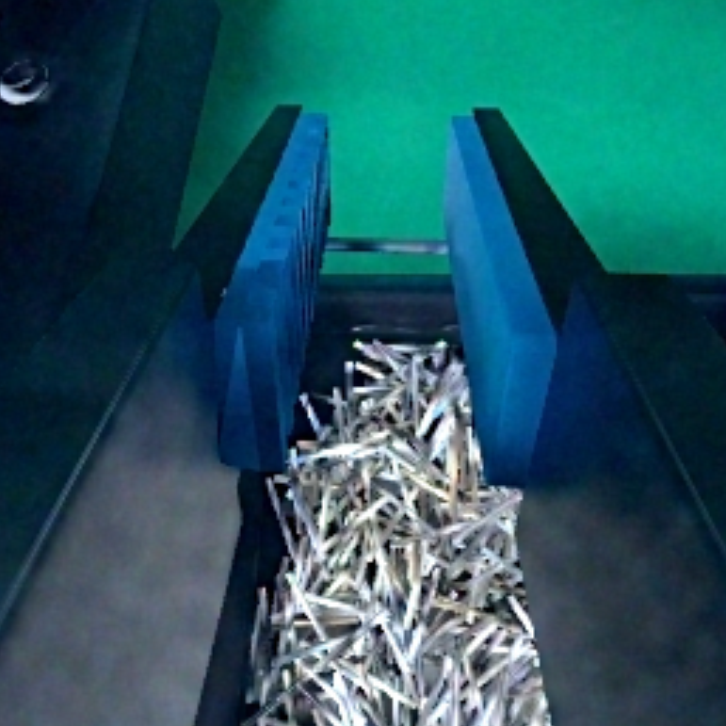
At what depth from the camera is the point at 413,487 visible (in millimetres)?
186

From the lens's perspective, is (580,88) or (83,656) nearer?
(83,656)

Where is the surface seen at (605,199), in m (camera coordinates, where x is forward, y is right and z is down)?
(0.206, 0.088, -0.062)

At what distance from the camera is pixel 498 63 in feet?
0.720

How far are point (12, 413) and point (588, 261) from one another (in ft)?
0.132

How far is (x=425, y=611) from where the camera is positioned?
0.586ft

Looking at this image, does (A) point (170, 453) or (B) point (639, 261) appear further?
(B) point (639, 261)

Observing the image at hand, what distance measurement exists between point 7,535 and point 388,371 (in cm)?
17.8

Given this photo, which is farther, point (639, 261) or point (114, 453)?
point (639, 261)

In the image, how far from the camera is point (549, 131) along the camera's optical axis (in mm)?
213

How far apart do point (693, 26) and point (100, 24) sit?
0.224 meters

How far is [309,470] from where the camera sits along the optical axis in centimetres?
18.7

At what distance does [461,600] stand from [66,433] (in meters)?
0.174

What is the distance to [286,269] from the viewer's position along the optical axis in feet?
0.155

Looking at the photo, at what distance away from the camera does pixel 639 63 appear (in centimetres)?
21.5

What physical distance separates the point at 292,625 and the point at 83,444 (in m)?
0.172

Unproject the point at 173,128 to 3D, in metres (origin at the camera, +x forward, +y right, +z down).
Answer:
(0.203, -0.070, -0.088)

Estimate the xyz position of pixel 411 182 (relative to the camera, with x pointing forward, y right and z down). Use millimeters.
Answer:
(213, 18, -70)

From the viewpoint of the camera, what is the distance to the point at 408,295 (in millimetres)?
166

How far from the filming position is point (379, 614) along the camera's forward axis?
0.179 meters

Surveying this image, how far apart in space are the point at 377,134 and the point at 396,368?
0.311ft
